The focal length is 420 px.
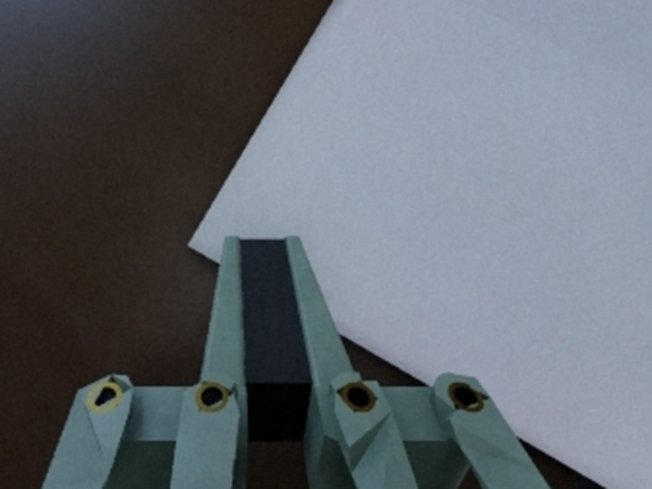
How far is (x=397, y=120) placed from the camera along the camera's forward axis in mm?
177

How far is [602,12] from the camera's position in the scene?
0.670 ft

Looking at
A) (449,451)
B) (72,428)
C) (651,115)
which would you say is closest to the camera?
(72,428)

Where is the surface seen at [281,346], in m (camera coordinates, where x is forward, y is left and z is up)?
(0.096, 0.012, -0.022)

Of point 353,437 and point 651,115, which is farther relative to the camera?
point 651,115

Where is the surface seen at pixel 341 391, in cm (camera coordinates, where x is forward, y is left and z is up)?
(8.5, -0.1, -2.7)

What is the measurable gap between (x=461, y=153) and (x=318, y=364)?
0.121 meters

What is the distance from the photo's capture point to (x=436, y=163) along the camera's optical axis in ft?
0.586

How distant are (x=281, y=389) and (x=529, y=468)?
0.042 metres

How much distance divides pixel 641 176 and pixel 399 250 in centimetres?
10.2

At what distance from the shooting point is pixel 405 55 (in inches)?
7.17

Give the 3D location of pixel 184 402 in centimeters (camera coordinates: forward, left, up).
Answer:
(7.4, 2.6, -2.8)

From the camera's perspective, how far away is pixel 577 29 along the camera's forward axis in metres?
0.201

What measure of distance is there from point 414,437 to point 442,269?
97 millimetres

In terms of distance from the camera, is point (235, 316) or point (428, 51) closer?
point (235, 316)

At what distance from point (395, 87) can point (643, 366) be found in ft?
0.439

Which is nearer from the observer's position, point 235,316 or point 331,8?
point 235,316

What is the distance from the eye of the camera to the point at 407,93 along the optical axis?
0.180 meters

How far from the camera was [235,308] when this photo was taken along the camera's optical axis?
0.331 feet

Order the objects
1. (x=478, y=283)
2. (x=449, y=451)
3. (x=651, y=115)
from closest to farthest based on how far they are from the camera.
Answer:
(x=449, y=451) < (x=478, y=283) < (x=651, y=115)

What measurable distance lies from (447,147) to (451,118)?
0.013 m

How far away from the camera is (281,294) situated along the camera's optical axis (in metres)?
0.109

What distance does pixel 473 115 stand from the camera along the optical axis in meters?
0.185
